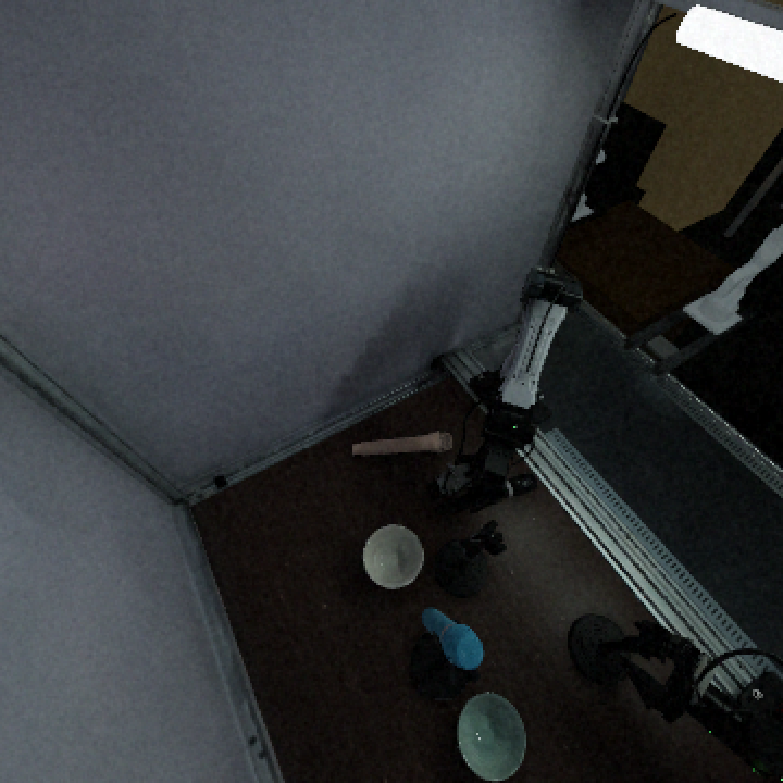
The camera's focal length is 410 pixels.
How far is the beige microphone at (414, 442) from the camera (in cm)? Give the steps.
Actual span ≈ 23.3 cm
Edges: (352, 445), (451, 441)
Apparent span = √((451 - 352)² + (445 - 441)²) = 99 px
Distance from the camera = focal length · actual span / apparent span = 410 · 23.3 / 99 = 96.5 cm
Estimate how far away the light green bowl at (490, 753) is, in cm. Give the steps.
Actual span ≈ 11.1 cm
Edges: (457, 736), (526, 736)
Apparent span = 526 - 457 = 69 px
Distance from the camera = focal length · actual span / apparent span = 410 · 11.1 / 69 = 66.0 cm
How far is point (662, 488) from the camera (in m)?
0.972
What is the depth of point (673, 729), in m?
0.723
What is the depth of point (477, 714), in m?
0.709
